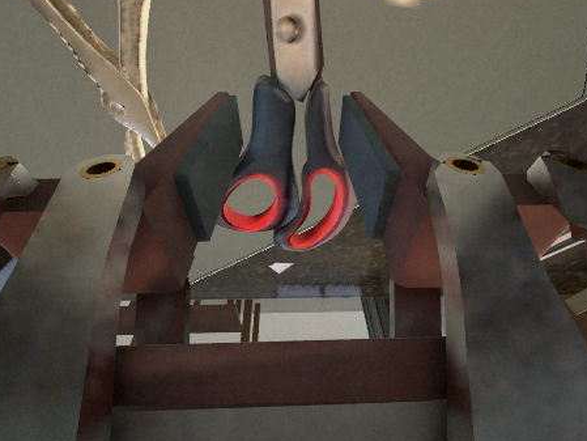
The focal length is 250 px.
Which one is closer to the lens, the surface at x=394, y=407 or the surface at x=194, y=246, in this image?
The surface at x=394, y=407.
How far does the surface at x=135, y=369 lie from the point of view of this shot, in millimeters?
23 mm.
Which lies at the greater depth: the surface at x=464, y=301 or the surface at x=41, y=195?
The surface at x=41, y=195.
Please report the distance between the lens and the surface at x=290, y=110. Give it in millimeters.
94 mm.
How far off is the surface at x=477, y=367 from whoever took this picture, in millimeters?
18 mm.
